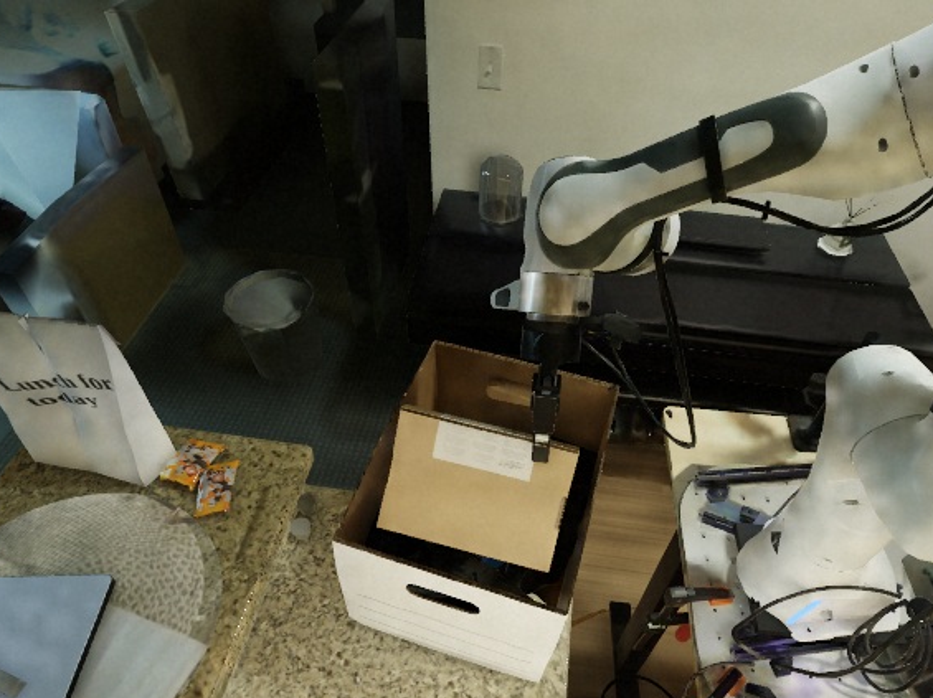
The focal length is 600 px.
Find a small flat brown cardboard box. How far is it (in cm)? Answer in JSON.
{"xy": [494, 507], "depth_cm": 76.4}
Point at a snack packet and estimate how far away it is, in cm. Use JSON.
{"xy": [212, 482], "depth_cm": 96.6}
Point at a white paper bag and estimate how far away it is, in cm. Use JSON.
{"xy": [83, 380], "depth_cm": 85.0}
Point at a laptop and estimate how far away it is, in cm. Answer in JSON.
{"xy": [25, 641], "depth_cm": 79.4}
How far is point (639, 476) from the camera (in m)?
2.161
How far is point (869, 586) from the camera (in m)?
0.799
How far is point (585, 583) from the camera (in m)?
1.890
